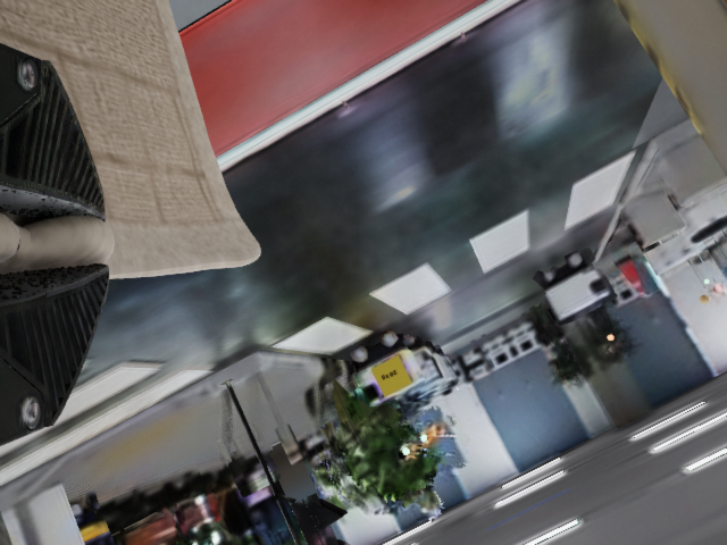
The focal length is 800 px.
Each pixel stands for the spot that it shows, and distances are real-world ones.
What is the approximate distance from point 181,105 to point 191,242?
58 mm

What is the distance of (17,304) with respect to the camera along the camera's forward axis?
146 millimetres

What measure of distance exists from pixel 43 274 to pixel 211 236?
0.305ft

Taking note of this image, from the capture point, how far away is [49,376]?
16.0 centimetres

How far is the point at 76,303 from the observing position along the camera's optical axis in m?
0.176

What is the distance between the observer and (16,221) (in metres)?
0.185

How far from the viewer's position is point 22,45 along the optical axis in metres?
0.221

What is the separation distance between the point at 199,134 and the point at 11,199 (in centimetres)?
13.6

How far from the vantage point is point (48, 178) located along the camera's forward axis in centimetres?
15.9

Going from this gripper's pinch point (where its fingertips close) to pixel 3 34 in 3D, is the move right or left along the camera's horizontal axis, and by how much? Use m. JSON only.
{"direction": "left", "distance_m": 0.026}

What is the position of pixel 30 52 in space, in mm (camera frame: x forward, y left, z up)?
(223, 92, 61)

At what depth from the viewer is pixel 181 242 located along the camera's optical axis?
25.7 cm

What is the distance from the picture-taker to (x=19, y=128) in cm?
14.9

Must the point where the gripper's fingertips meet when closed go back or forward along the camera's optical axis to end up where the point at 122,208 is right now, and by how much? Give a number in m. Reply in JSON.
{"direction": "forward", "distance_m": 0.035}

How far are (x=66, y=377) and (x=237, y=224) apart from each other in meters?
0.127

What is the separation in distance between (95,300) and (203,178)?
4.20 inches

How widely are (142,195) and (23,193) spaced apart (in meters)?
0.098

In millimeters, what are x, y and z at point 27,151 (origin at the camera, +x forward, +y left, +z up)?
(151, 63, 23)

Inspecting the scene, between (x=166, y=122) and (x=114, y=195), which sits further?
(x=166, y=122)

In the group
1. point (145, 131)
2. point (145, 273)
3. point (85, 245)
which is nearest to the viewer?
point (85, 245)

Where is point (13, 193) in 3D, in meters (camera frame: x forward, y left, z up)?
(0.153, 0.067, 0.015)

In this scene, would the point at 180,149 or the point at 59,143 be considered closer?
the point at 59,143

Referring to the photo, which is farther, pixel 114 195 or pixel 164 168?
pixel 164 168

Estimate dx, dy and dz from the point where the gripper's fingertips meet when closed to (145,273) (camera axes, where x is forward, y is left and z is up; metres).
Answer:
(0.032, -0.007, -0.007)

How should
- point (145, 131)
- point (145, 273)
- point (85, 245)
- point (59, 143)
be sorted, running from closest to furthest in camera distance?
point (59, 143), point (85, 245), point (145, 273), point (145, 131)

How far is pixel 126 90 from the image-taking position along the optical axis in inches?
10.17

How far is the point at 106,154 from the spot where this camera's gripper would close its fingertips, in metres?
0.046
